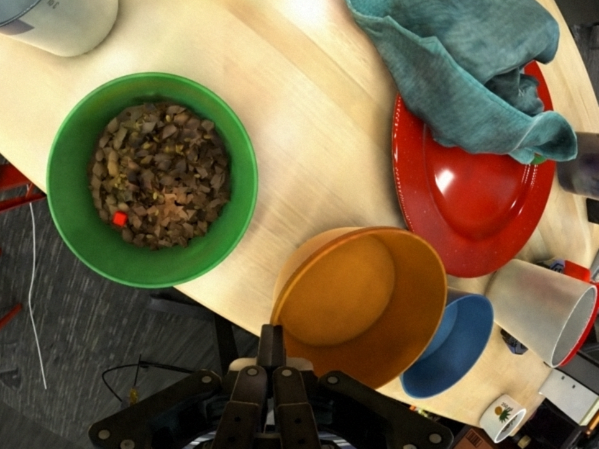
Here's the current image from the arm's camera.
Prompt: What is the vertical displacement of the blue towel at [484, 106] from the gripper axis in the gripper frame in cm?
Response: up by 13.6 cm

Prompt: What's the left/right, up/down, in/out move that gets the jaws onto the green bowl at [91, 115] in cm?
Response: left by 10.5 cm; up by 12.5 cm; forward by 1.6 cm

Prompt: Measure how far the tall white cup at [540, 308] is from the gripper's fingertips. Report lengths in cm.
Response: 27.5 cm

Prompt: how far is the blue towel off the gripper centerline, left or right in cm?
Response: right by 14.1 cm

